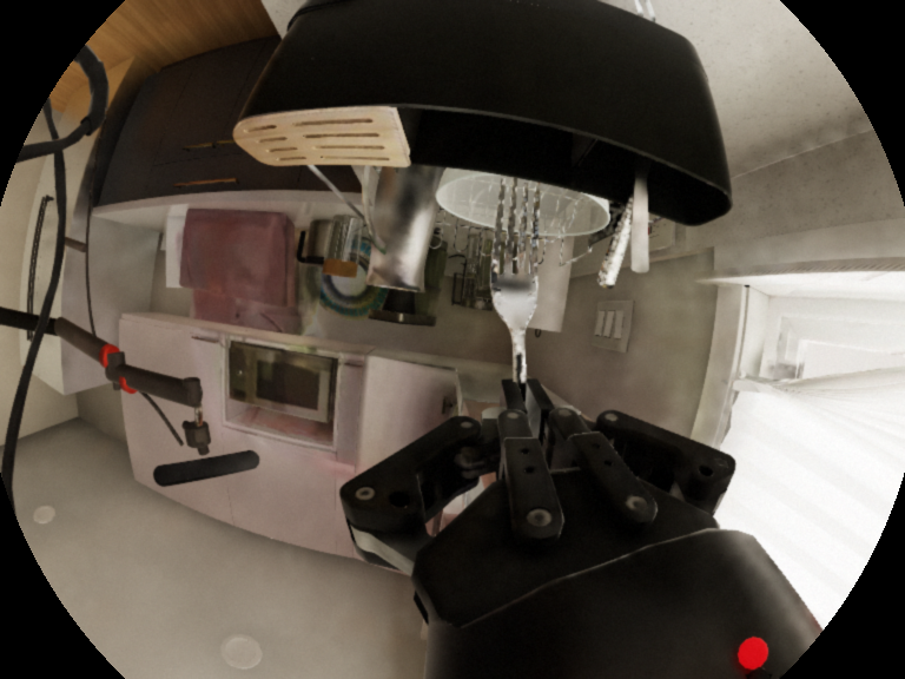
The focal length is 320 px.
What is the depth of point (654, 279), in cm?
56.9
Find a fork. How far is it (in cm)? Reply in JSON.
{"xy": [513, 290], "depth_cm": 16.3}
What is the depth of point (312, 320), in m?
1.368
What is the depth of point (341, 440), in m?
1.238
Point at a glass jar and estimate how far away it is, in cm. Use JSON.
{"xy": [344, 238], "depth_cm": 97.6}
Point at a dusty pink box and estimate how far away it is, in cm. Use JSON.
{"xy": [240, 241], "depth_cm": 95.0}
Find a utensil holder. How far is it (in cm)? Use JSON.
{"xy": [607, 83], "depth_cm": 11.3}
